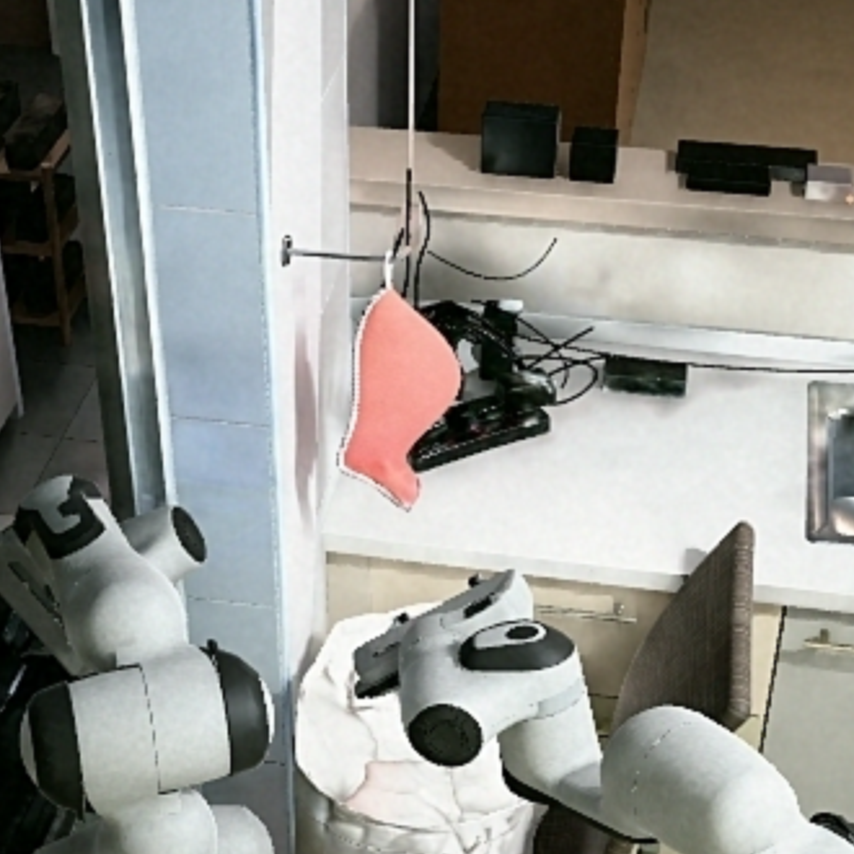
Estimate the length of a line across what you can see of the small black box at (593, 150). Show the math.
True size: about 8.8 cm
Opposite edges: (593, 126), (593, 183)
Size in the image = 183 - 126 = 57 px
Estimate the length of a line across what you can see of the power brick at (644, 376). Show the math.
True size: about 13.1 cm
Opposite edges: (603, 374), (687, 380)
Size in the image = sqrt((687 - 603)^2 + (380 - 374)^2) = 84 px
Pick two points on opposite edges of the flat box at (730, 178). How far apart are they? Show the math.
True size: about 12.5 cm
Opposite edges: (688, 175), (770, 181)
Size in the image = sqrt((770 - 688)^2 + (181 - 175)^2) = 82 px
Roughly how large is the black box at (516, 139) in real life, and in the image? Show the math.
True size: about 12.1 cm
Opposite edges: (481, 137), (558, 142)
Size in the image = sqrt((558 - 481)^2 + (142 - 137)^2) = 77 px
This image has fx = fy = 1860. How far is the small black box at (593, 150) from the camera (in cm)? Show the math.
Depth = focal length * true size / size in the image = 1860 * 8.8 / 57 = 287.2 cm
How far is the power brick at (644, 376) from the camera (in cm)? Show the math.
Depth = focal length * true size / size in the image = 1860 * 13.1 / 84 = 290.1 cm
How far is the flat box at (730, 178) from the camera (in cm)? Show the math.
Depth = focal length * true size / size in the image = 1860 * 12.5 / 82 = 283.5 cm
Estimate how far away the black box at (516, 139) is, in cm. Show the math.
Depth = focal length * true size / size in the image = 1860 * 12.1 / 77 = 292.3 cm
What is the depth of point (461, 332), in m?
2.855
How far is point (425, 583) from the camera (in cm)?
272.0
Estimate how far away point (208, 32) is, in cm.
199.0
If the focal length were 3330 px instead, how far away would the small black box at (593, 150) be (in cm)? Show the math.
Depth = focal length * true size / size in the image = 3330 * 8.8 / 57 = 514.1 cm
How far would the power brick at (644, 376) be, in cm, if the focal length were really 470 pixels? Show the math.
Depth = focal length * true size / size in the image = 470 * 13.1 / 84 = 73.3 cm
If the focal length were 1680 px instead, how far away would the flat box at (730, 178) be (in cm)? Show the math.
Depth = focal length * true size / size in the image = 1680 * 12.5 / 82 = 256.1 cm
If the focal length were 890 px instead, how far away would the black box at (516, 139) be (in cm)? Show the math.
Depth = focal length * true size / size in the image = 890 * 12.1 / 77 = 139.9 cm
